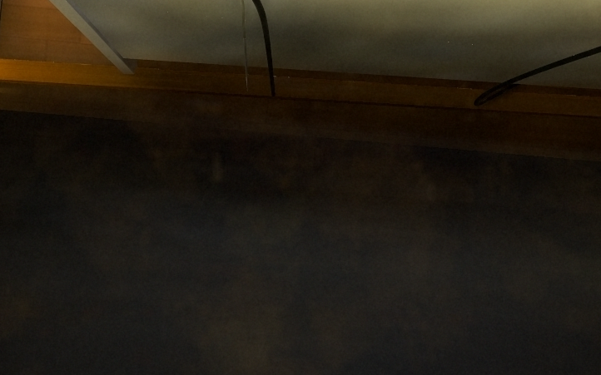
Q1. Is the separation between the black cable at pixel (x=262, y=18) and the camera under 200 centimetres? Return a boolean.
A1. True

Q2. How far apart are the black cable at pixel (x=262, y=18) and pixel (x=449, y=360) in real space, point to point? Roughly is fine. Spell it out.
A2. Seventy-seven centimetres

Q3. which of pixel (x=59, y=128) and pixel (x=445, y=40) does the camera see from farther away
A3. Pixel (x=59, y=128)

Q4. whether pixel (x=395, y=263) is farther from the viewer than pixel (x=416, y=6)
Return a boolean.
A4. True

